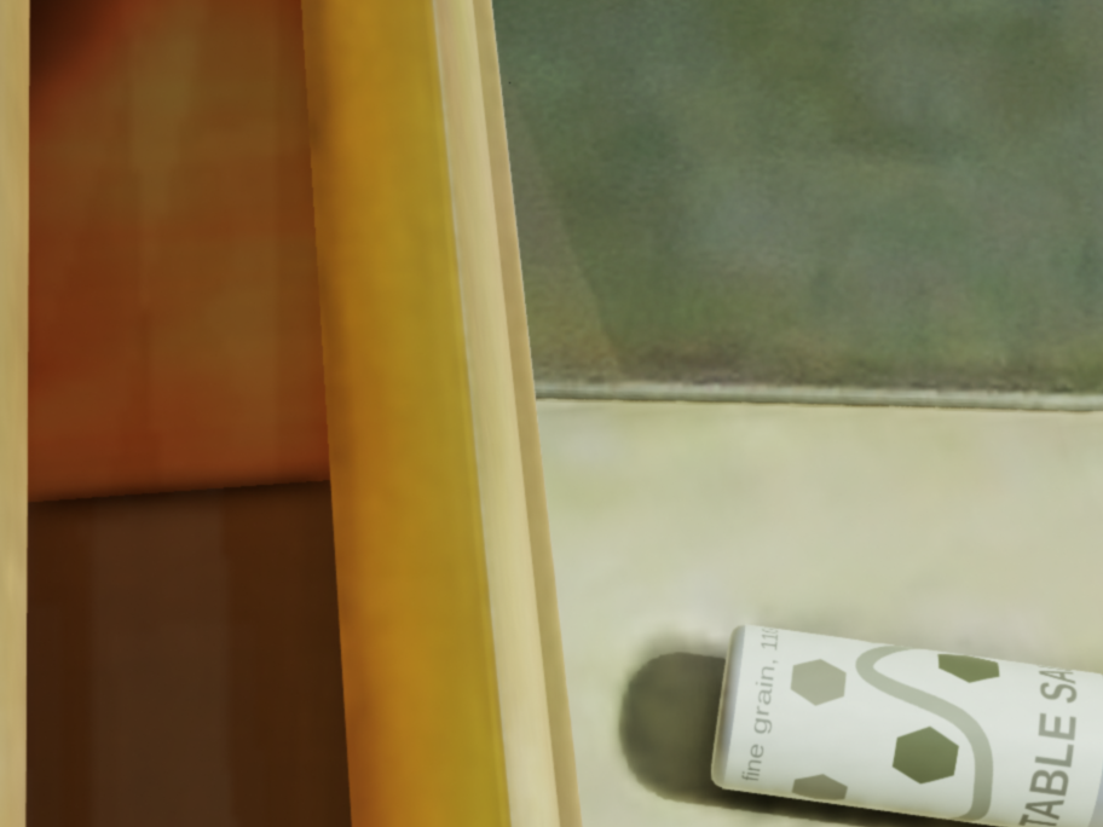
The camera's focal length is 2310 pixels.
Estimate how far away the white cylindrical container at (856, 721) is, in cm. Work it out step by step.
Actual span ≈ 3.7 cm
Edges: (924, 816), (947, 653)
Span in the image = sqrt((947 - 924)^2 + (816 - 653)^2) = 165 px
Depth = focal length * actual span / span in the image = 2310 * 3.7 / 165 = 51.8 cm
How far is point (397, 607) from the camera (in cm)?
17.3
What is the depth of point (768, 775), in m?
0.51
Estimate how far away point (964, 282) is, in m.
0.60
